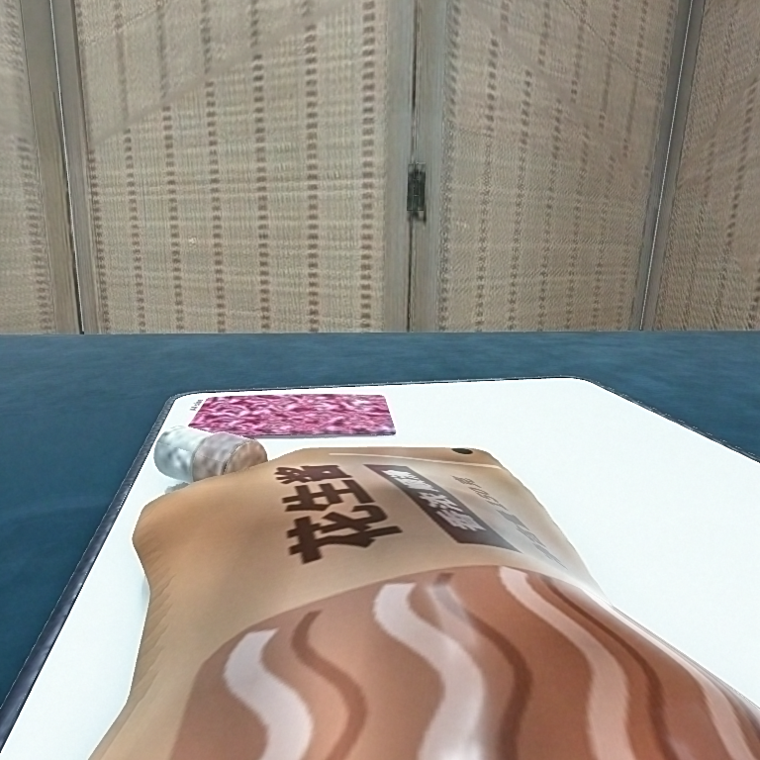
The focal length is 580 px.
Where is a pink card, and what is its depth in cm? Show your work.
Location: (245, 412)
Opposite edges: (195, 415), (390, 414)
Apparent size = sqrt((390 - 195)**2 + (415 - 414)**2) = 195 px
Physical size ~ 8.5 cm
Distance = focal length * physical size / apparent size = 580 * 8.5 / 195 = 25.3 cm
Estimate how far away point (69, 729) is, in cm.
9.6
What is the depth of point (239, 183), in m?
0.647
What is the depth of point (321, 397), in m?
0.276
